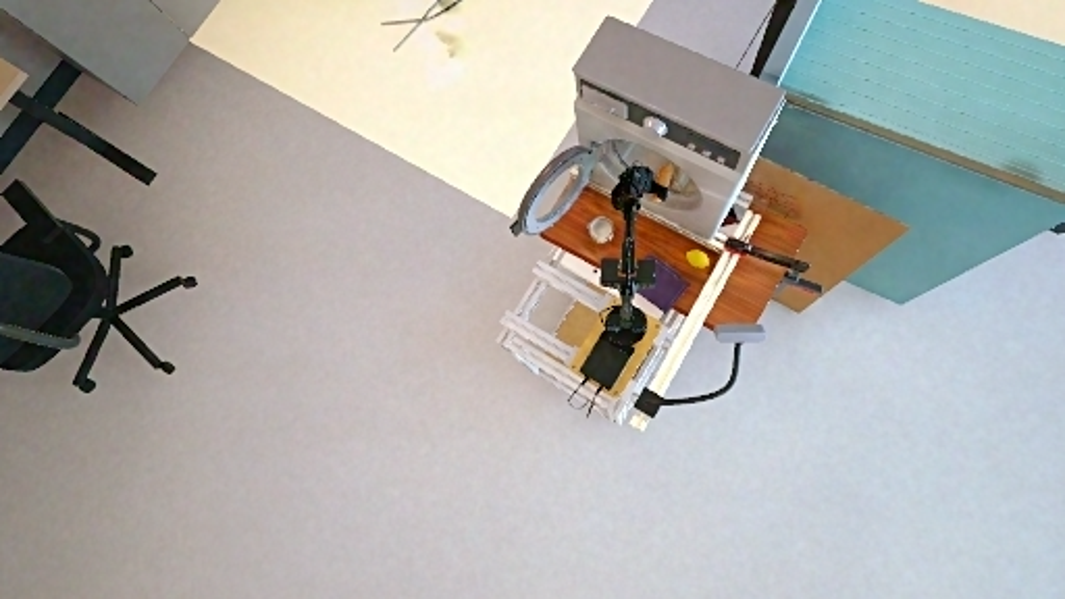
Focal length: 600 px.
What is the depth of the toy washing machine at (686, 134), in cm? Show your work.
Real size ≈ 39.3 cm
Endpoints: (574, 78), (752, 167)
Size in pixels = sqrt((752 - 574)^2 + (167 - 78)^2) = 199 px
Depth = focal length * real size / size in pixels = 600 * 39.3 / 199 = 118.5 cm
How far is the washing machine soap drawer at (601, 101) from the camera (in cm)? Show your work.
Real size ≈ 10.1 cm
Endpoints: (582, 92), (625, 112)
Size in pixels = sqrt((625 - 582)^2 + (112 - 92)^2) = 47 px
Depth = focal length * real size / size in pixels = 600 * 10.1 / 47 = 128.9 cm
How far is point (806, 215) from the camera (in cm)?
155.3
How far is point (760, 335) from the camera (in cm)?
109.6
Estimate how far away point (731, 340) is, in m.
1.108
